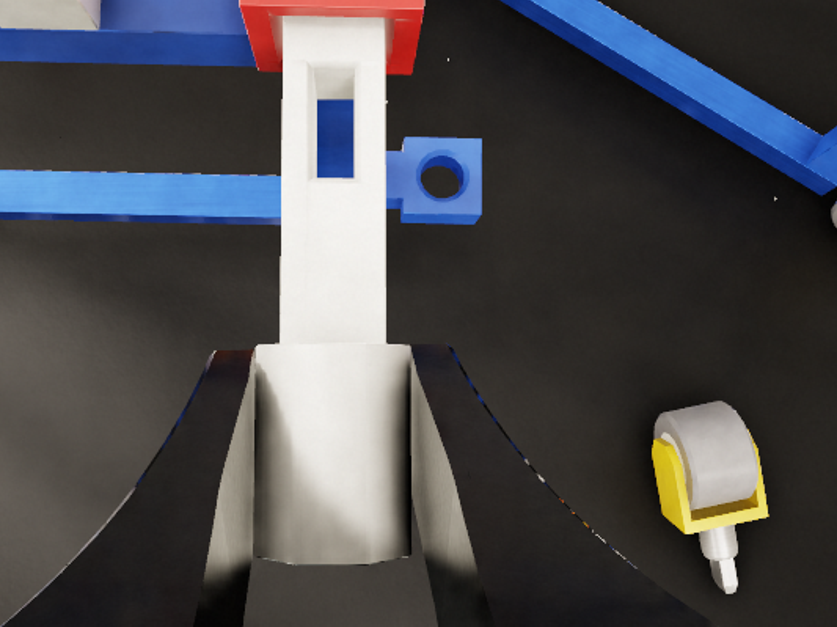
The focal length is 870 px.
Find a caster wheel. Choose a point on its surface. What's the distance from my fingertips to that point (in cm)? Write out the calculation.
Where the fingertips would meet: pixel (334, 395), depth: about 14.4 cm
Caster wheel: pixel (702, 484), depth: about 33.5 cm
Forward = object depth - fingertip depth = 33.5 - 14.4 = 19.1 cm
Right of the fingertips: about 13.6 cm
Down from the fingertips: about 5.3 cm
Total distance = sqrt(forward^2 + right^2 + down^2) = sqrt(19.1^2 + 13.6^2 + 5.3^2) = 24.0 cm
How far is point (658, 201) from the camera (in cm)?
39.4
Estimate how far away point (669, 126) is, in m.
0.400
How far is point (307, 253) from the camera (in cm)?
13.3
